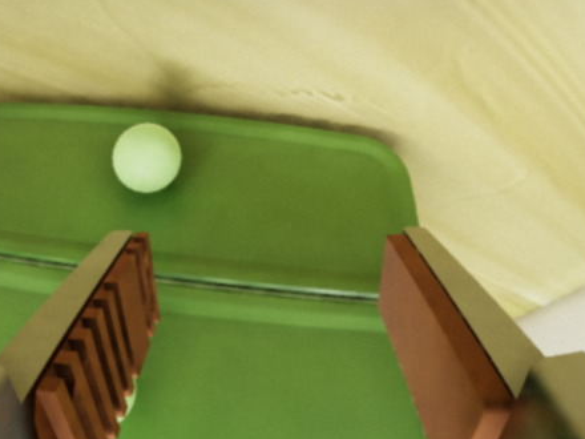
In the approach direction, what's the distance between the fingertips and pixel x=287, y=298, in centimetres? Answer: 4.4
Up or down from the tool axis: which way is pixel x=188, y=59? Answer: up
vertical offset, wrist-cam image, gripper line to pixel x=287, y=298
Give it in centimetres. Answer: 3.2 down
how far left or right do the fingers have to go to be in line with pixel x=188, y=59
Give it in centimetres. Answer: 2.9 left
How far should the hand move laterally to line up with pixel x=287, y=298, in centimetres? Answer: 0.6 right
